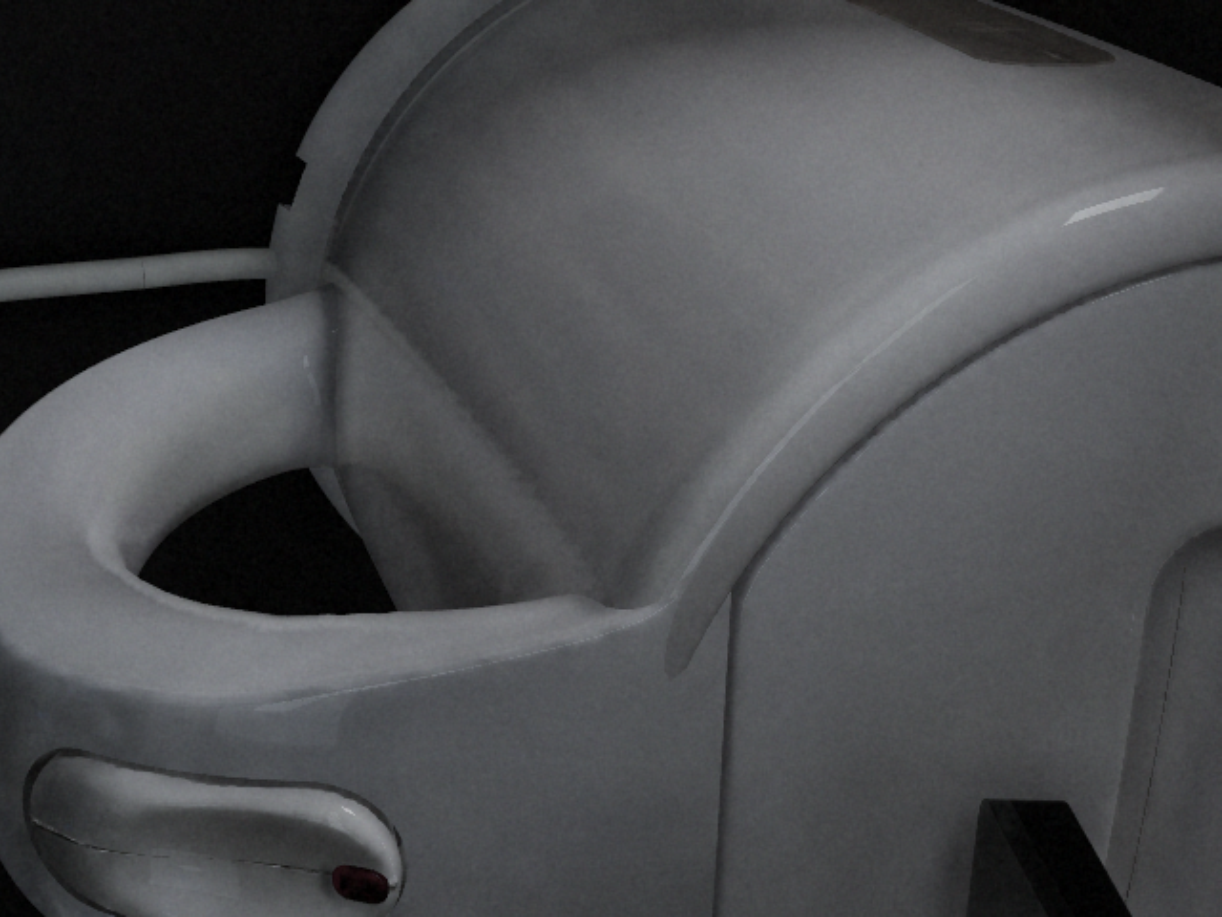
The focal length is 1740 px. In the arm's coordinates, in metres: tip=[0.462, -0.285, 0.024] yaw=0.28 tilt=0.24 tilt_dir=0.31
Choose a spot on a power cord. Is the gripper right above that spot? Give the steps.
Power cord: at (63, 285)
Going straight down, the gripper lands at: (436, 707)
Error right in the picture ≈ -0.034 m
Error up in the picture ≈ 0.008 m
Picture right, in the arm's axes = (cos(yaw), sin(yaw)) = (cos(0.28), sin(0.28)) = (0.961, 0.276)
Picture up, in the arm's axes = (-sin(yaw), cos(yaw)) = (-0.276, 0.961)
Move = error right × picture right + error up × picture up = -0.034 × (0.961, 0.276) + 0.008 × (-0.276, 0.961) = (-0.035, -0.002) m
Goal = tip + move = (0.462, -0.285) + (-0.035, -0.002) = (0.427, -0.287) m
Length of the move = √((-0.035)² + (-0.002)²) = 0.035 m
Lined up (within 0.02 m)? 0.035 ≥ 0.02, so no
